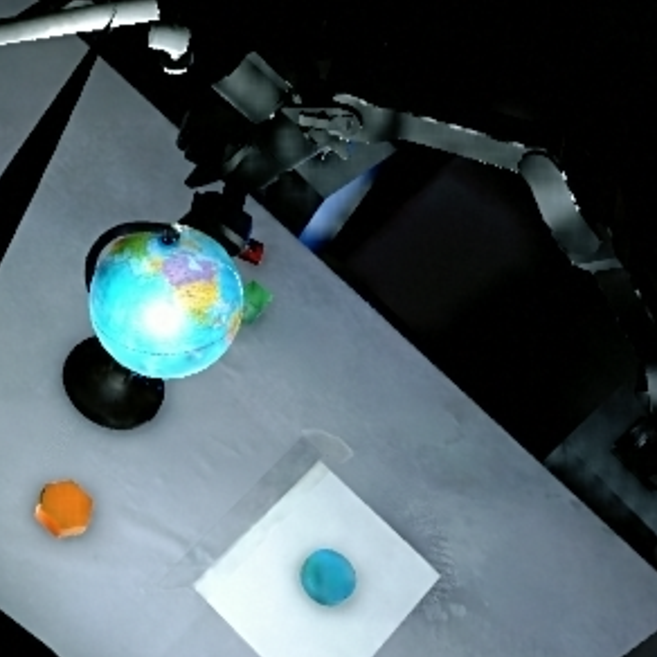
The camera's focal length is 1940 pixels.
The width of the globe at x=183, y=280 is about 0.13 m.
